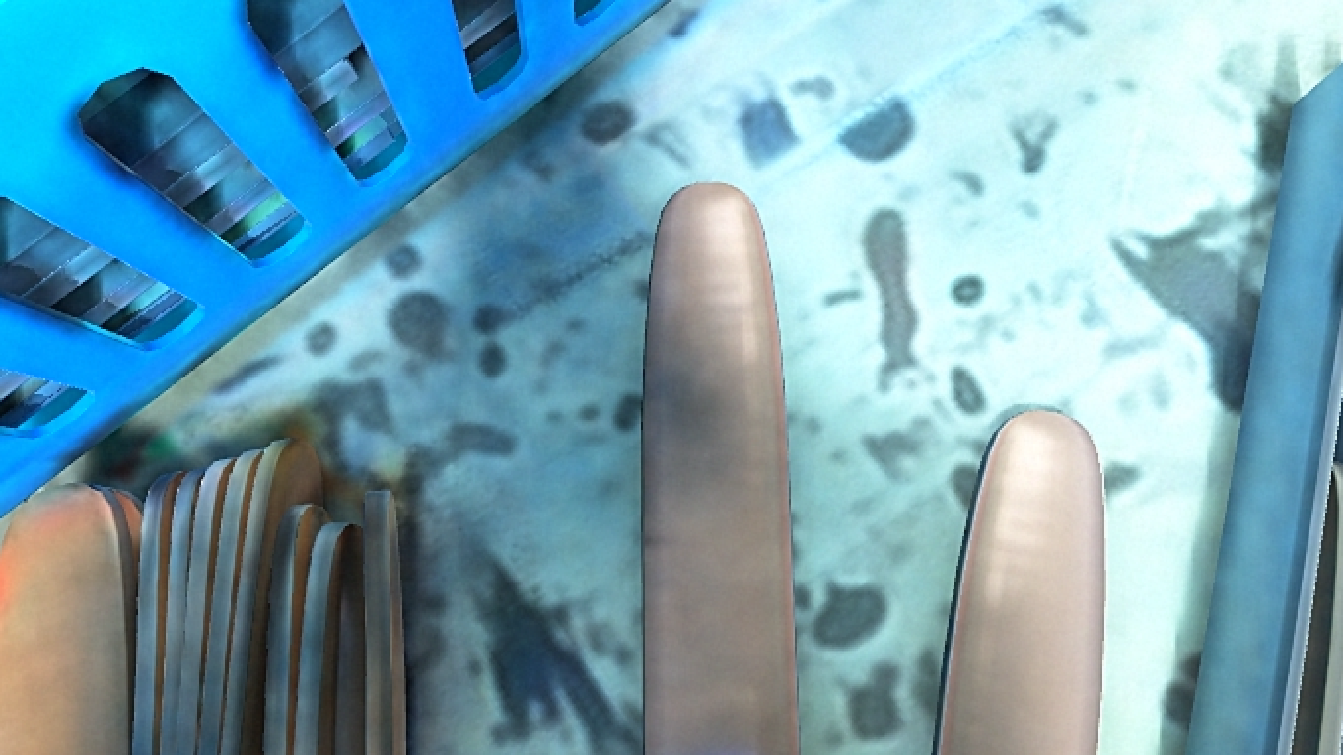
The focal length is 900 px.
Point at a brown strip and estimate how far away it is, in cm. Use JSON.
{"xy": [730, 395], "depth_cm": 13.3}
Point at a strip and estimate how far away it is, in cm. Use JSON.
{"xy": [375, 529], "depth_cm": 11.6}
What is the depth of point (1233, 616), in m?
0.122
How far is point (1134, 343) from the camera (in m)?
0.137
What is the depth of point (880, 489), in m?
0.133
